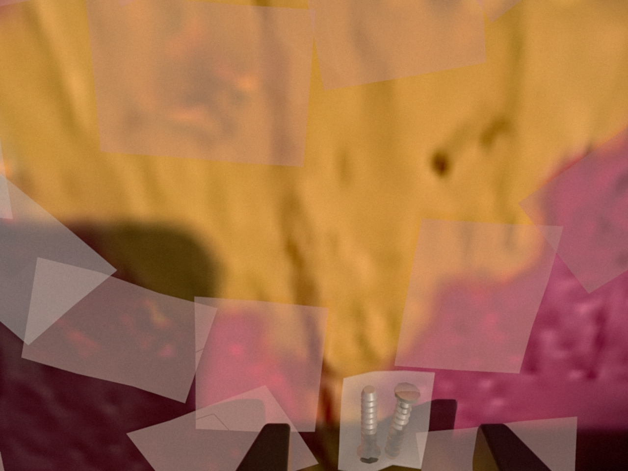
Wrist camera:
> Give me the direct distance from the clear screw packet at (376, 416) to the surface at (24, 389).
Around 6.0 centimeters
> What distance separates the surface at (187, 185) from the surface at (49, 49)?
Around 2.5 centimeters
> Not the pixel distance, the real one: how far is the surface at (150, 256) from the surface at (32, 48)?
Around 3.3 centimeters
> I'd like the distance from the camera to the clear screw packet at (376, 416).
Around 10.8 centimeters
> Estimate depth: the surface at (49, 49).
Around 8.3 centimeters
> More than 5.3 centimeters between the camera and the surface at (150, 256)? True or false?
True
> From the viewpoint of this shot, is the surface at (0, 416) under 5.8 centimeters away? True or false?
False
